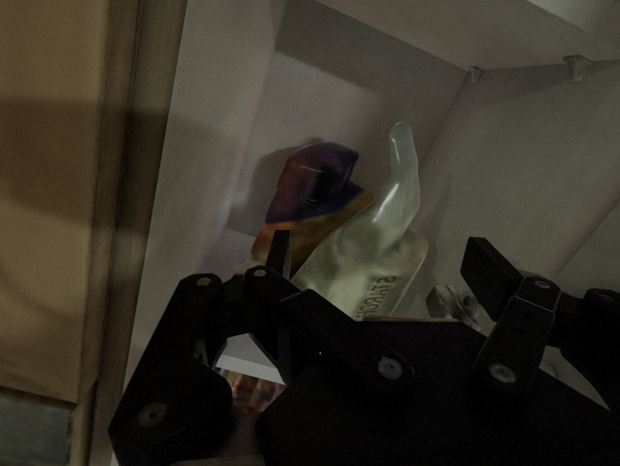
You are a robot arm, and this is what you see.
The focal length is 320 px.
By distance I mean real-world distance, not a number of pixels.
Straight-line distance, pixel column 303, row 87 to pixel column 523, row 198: 27.8 cm.
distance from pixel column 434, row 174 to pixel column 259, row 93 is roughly 22.5 cm
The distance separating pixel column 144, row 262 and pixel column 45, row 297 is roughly 4.8 cm.
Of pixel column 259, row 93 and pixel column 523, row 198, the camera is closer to pixel column 523, row 198.
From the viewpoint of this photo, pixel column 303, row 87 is 39.2 cm away.
